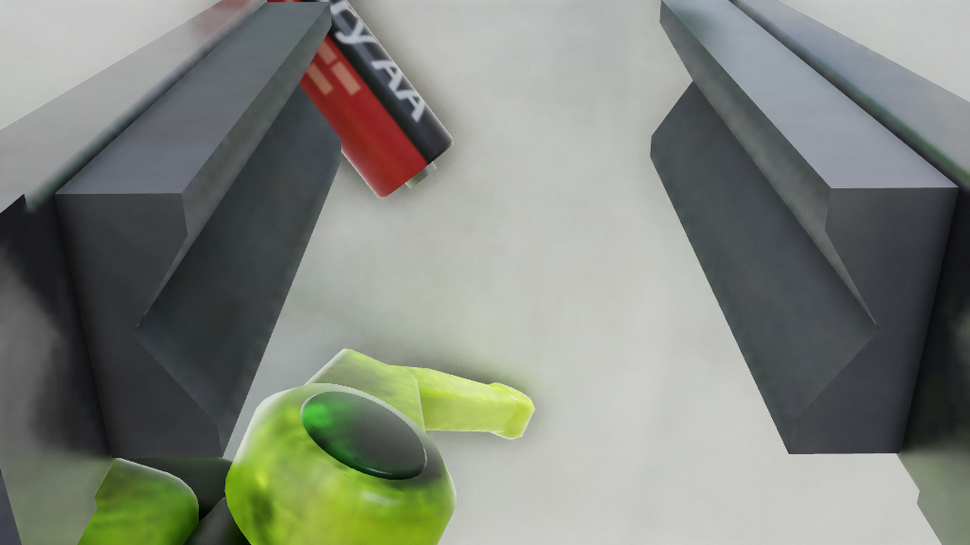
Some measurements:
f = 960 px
how much left or right till im lined up with point column 339, row 36
I need it in cm.
2.1 centimeters to the left.
how much left or right till im lined up with point column 349, row 84
I need it in cm.
2.0 centimeters to the left.
how much left or right till im lined up with point column 499, row 431
I need it in cm.
0.1 centimeters to the right.
From the hand camera, give point column 349, row 84's vertical offset from the gripper centerline. I need it in cm.
Should be 0.5 centimeters down.
From the gripper's perspective, how far above or below its aim is point column 499, row 431, in cm?
That's 6.0 centimeters down, gripper frame.
